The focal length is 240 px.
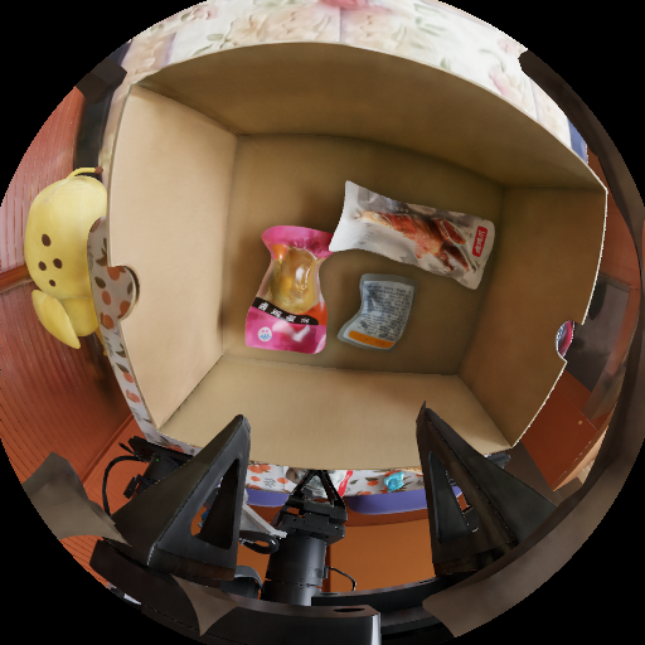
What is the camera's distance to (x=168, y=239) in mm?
130

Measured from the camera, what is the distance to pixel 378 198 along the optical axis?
0.17 meters

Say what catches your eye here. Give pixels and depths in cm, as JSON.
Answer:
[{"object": "pink snack pack", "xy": [284, 302], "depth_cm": 19.7}, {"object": "white meat snack pack", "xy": [464, 256], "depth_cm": 19.1}]

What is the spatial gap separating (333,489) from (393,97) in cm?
34.7

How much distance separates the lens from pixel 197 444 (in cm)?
14.5

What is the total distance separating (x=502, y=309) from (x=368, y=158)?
0.19 meters

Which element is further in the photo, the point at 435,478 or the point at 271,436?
the point at 271,436

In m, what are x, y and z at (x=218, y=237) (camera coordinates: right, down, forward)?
(-0.094, -0.077, 0.189)

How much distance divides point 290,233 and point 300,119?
0.10 metres

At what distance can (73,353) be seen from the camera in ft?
1.46

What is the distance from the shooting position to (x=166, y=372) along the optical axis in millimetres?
152

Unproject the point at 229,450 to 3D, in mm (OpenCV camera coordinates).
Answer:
(-34, 48, 74)

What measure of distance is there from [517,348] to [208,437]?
0.909 ft

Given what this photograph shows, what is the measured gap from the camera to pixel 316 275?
0.21m

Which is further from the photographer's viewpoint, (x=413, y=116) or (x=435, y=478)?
(x=413, y=116)

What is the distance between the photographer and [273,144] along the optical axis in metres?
0.17

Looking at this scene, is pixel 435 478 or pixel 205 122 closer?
pixel 435 478

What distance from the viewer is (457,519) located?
61mm
